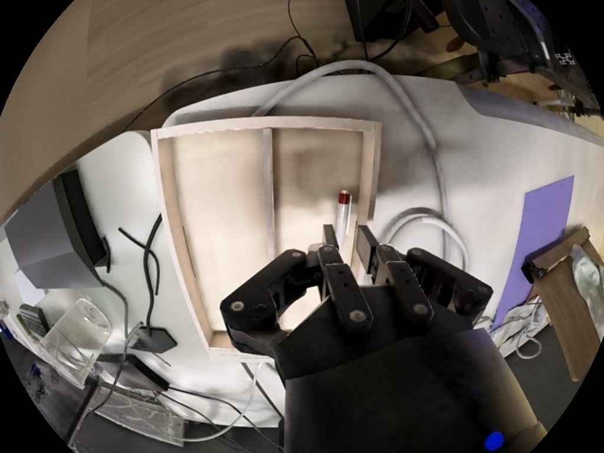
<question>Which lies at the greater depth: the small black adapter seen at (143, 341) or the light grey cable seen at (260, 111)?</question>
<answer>small black adapter</answer>
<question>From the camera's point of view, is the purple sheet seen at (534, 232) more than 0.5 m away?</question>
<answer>no</answer>
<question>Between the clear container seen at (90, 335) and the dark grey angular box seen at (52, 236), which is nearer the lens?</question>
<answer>dark grey angular box</answer>
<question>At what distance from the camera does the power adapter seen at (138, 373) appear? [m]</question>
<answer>0.300</answer>
